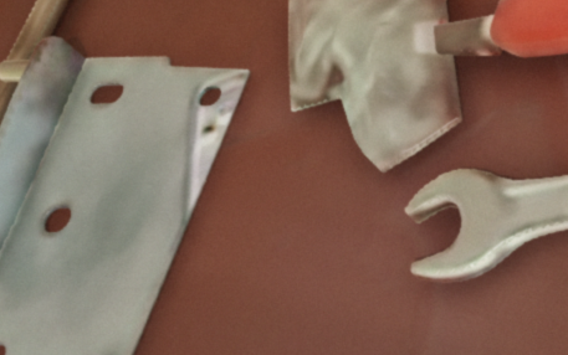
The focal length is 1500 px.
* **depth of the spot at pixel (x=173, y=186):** 31.8 centimetres
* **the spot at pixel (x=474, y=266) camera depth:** 26.3 centimetres
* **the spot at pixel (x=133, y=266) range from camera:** 31.2 centimetres
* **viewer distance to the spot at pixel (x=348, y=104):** 29.9 centimetres
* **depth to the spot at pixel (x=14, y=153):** 34.0 centimetres
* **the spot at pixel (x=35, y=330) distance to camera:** 31.8 centimetres
